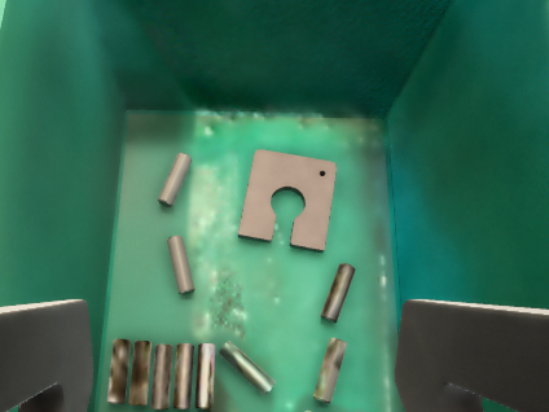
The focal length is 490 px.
the slotted metal plate at pixel 308,179 distance from the surface at 523,125:
13.2 cm
the surface at 345,109 range from camera:
31.6 cm
Distance (the surface at 258,201, the surface at 342,398):
11.7 cm
the surface at 341,333 rearward offset from the surface at 523,125:
9.0 cm
depth of the slotted metal plate at pixel 308,179:
29.5 cm
distance the surface at 168,337 to the surface at 341,333:
9.5 cm
